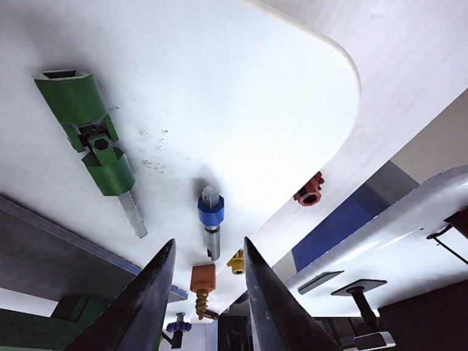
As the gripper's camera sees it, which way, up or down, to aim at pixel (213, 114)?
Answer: That's a move up.
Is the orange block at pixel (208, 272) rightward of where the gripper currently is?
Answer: Nope
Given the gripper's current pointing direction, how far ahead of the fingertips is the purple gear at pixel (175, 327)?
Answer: Around 4.0 inches to go.
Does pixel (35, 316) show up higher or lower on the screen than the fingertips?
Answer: Pixel (35, 316) is lower in the picture.
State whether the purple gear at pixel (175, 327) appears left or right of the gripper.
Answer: Left for the purple gear at pixel (175, 327).
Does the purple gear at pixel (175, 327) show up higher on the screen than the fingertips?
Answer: Nope.
